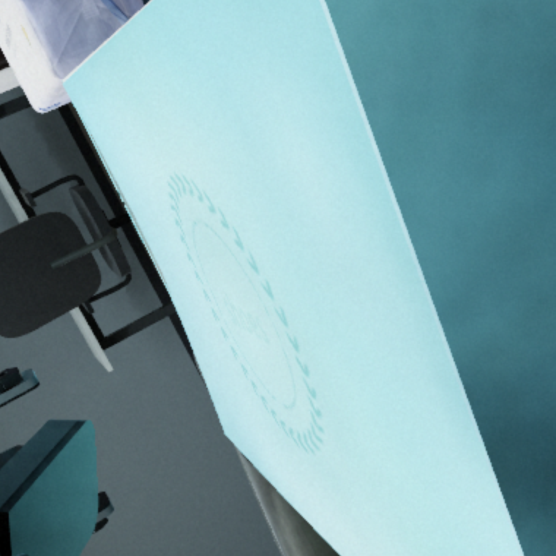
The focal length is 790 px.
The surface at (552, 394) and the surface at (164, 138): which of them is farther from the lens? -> surface at (164, 138)
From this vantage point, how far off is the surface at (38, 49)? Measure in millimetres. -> 546
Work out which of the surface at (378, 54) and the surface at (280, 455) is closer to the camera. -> surface at (378, 54)
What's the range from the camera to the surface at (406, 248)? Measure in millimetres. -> 135
